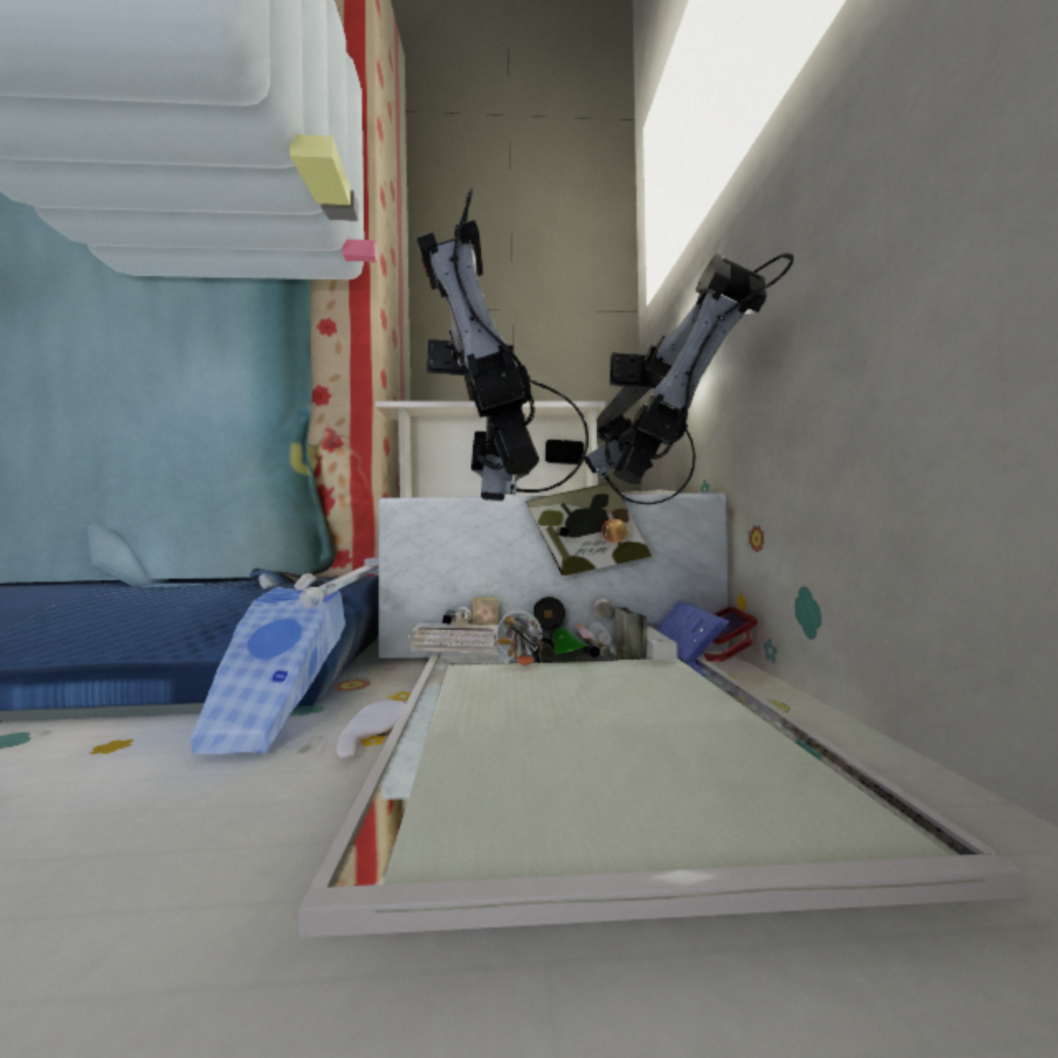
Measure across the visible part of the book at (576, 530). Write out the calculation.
True size ≈ 22.7 cm
Edges: (544, 538), (632, 518)
Size in the image = sqrt((632 - 544)^2 + (538 - 518)^2) = 90 px
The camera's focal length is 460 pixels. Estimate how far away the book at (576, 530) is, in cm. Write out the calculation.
Depth = focal length * true size / size in the image = 460 * 22.7 / 90 = 116.0 cm
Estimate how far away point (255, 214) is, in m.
1.020
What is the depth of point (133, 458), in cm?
124.6
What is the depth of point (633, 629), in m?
1.042
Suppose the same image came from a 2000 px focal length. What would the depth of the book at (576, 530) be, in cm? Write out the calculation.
Depth = focal length * true size / size in the image = 2000 * 22.7 / 90 = 504.4 cm
